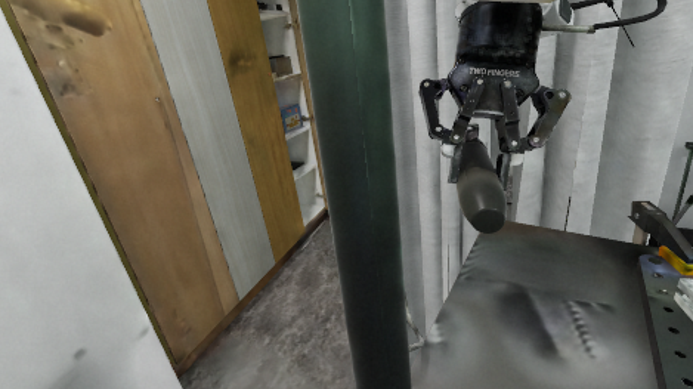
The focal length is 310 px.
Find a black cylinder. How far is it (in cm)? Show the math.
Pixel: (479, 184)
Edge pixels: (456, 188), (496, 173)
Size in pixels = sqrt((496 - 456)^2 + (188 - 173)^2) = 43 px
Actual size ≈ 3.9 cm
Depth = focal length * actual size / size in pixels = 310 * 3.9 / 43 = 28.1 cm
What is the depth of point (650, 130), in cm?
56.9
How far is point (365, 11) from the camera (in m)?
0.09
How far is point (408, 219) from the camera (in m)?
0.84
